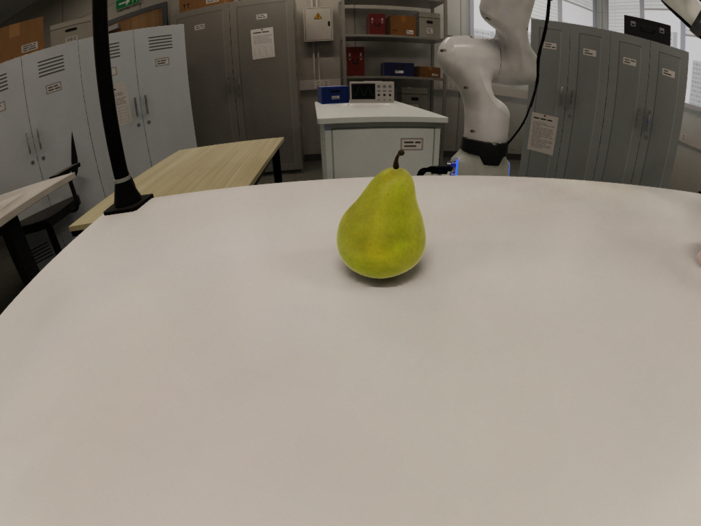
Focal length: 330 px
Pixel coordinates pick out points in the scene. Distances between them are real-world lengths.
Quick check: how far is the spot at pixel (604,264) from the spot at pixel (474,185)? 256 millimetres.
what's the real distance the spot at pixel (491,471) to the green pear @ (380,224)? 181 millimetres.
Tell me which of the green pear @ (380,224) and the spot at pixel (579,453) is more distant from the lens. The green pear @ (380,224).
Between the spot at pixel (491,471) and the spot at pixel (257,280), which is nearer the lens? The spot at pixel (491,471).
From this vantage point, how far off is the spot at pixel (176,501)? 120 millimetres.
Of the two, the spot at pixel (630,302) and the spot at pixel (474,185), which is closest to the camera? The spot at pixel (630,302).
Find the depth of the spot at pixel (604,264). 292 millimetres.
